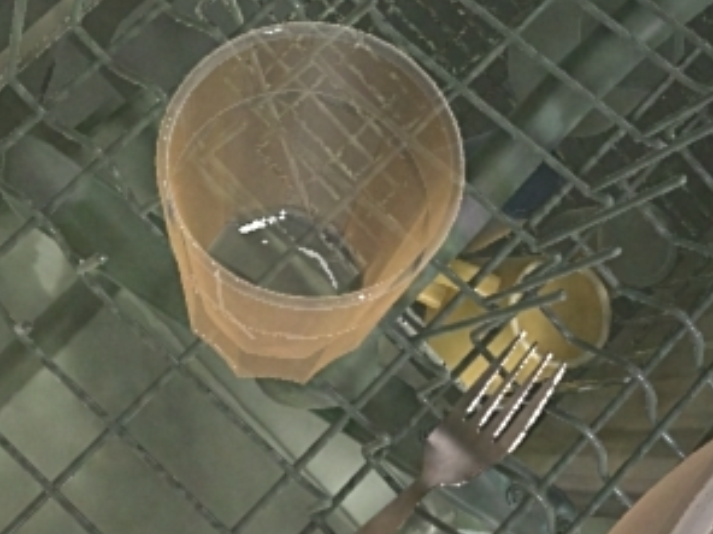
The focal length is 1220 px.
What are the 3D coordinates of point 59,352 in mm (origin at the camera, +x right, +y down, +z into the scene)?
(-183, 53, 734)

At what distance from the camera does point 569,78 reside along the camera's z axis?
0.50 metres

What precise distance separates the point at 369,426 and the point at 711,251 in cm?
17.2

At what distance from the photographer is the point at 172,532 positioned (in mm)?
730

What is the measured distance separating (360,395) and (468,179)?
0.10 meters

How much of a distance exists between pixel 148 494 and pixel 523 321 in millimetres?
249

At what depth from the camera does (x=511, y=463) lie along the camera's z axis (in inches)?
20.56

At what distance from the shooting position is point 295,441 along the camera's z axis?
809 millimetres

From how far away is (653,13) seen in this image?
1.705 ft

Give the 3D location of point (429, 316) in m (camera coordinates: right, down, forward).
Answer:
(0.047, 0.033, 0.812)

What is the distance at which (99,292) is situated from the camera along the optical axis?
17.70 inches

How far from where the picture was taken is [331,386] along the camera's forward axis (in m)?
0.45

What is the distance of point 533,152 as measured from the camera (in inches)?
19.44

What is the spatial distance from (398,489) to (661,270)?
0.37 meters
